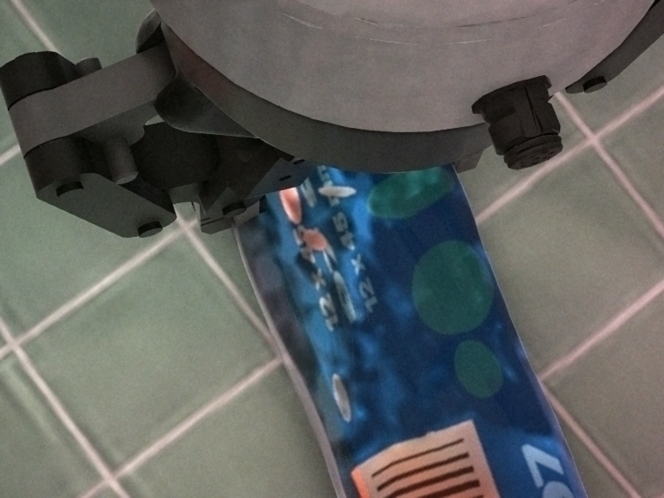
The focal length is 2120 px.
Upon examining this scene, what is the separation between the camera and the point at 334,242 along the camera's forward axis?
45.2 cm

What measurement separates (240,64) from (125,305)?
206 millimetres

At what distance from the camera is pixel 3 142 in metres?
0.500

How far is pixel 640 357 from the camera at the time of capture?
49.6cm

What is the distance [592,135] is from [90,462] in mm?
143

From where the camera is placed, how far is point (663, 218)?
506 millimetres

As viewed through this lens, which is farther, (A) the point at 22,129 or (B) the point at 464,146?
(A) the point at 22,129

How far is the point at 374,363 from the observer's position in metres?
0.449

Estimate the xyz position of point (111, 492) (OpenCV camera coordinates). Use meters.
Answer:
(-0.050, 0.055, 0.480)

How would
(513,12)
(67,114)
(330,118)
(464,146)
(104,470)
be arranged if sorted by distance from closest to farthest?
(513,12) → (330,118) → (464,146) → (67,114) → (104,470)

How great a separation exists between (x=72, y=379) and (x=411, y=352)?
8.5 centimetres

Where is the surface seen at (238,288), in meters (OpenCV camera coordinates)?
(-0.022, 0.009, 0.496)

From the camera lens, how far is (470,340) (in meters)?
0.453

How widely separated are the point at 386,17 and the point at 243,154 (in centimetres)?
15.4

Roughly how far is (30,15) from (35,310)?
0.074m

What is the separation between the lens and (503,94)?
28.9 centimetres

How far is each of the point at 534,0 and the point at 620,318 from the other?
0.250 metres

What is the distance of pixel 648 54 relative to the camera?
51.7cm

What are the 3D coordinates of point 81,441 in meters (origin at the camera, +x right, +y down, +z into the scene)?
(-0.057, 0.044, 0.482)

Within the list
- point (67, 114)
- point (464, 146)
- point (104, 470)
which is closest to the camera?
point (464, 146)

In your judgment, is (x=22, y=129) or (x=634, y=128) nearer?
(x=22, y=129)

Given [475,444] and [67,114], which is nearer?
[67,114]

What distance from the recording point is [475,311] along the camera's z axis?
45.5cm
